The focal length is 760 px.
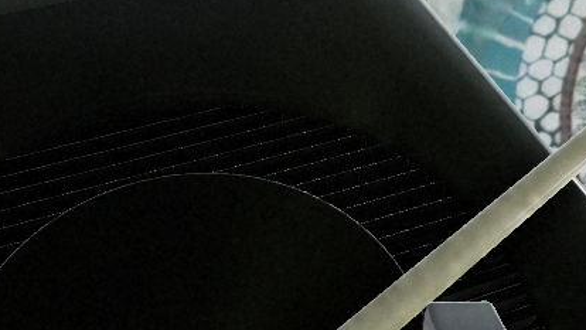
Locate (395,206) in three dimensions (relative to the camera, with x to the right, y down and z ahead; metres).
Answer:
(0.020, 0.008, 0.148)

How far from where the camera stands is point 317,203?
14.6 cm

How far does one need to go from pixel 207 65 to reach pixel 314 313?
0.068 m

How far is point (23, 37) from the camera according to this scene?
0.175 metres

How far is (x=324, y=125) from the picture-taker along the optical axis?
16.2 cm

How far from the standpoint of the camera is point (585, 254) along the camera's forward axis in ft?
0.452

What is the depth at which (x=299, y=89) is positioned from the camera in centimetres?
16.5

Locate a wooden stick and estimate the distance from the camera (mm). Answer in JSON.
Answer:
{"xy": [530, 191], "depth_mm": 139}

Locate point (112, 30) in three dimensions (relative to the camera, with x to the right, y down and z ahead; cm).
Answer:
(-4.2, -3.1, 17.8)

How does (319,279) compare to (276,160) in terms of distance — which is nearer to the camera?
(319,279)

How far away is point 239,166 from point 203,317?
3.7 cm

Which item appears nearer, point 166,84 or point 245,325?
point 245,325

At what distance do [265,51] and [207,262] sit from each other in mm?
59

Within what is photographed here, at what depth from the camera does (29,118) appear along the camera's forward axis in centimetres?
15.7

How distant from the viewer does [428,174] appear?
15.2 centimetres

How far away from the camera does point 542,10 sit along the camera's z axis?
40.4 centimetres

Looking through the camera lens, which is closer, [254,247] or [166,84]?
[254,247]

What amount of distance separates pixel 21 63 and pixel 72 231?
5.1 centimetres
